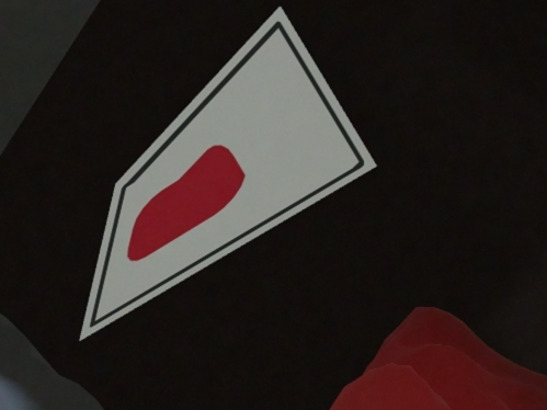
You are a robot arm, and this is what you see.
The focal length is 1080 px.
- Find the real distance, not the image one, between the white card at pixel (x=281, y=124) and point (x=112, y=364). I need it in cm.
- around 10.2 centimeters
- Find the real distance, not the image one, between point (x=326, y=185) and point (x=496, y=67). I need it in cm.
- around 5.9 centimeters
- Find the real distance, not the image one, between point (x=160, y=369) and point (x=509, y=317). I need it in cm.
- around 11.3 centimeters
